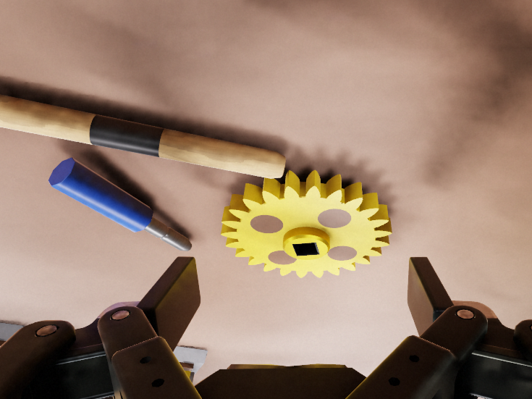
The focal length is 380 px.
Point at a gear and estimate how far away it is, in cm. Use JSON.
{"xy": [322, 239], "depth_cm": 16.3}
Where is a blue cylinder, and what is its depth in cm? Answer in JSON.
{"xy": [72, 180], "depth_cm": 14.0}
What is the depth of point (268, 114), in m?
0.133
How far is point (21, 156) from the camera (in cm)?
15.0
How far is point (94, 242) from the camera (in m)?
0.200
